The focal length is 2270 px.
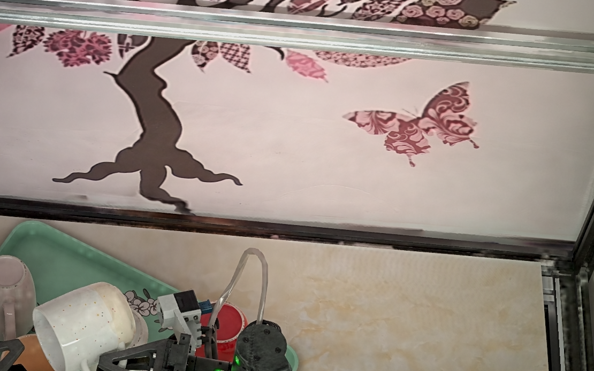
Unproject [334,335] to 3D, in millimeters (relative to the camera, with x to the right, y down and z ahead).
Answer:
(49, 200, 3016)

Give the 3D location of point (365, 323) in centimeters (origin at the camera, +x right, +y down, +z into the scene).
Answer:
(9.1, 18.4, 303.3)

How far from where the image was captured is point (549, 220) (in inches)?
124.57

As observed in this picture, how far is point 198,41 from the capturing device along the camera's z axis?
2.851 m

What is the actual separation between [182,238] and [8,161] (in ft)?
0.840

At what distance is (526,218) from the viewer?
124.43 inches

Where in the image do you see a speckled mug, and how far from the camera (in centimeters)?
[106, 324], 261.5 centimeters

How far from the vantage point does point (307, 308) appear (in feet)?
9.960

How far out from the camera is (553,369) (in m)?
3.071

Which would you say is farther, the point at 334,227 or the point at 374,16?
the point at 334,227

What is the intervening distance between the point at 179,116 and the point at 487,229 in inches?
19.35

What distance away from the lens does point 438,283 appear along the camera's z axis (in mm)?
3085

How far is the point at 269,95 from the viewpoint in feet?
9.668

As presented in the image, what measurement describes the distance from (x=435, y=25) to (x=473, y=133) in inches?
9.62

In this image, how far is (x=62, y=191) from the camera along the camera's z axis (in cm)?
309.9

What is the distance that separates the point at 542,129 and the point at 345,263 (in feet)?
1.076

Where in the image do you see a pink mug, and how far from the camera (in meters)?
(1,285), 2.872 meters

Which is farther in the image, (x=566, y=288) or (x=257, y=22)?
(x=566, y=288)
